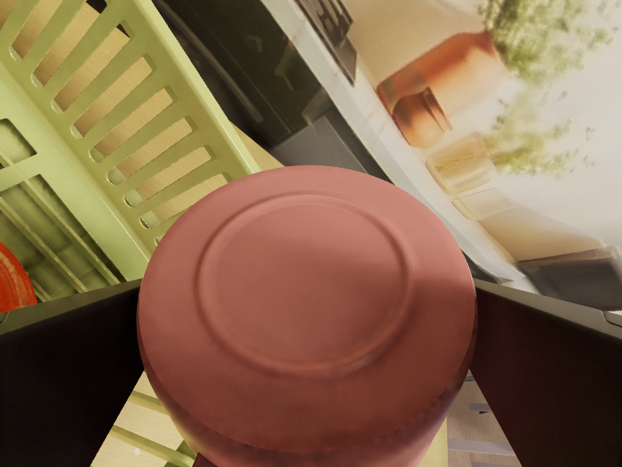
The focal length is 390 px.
### L/R offset to the light green dish rack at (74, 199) from the tips?
left 17.2 cm

### Depth of the light green dish rack from the viewer?
29.2 cm

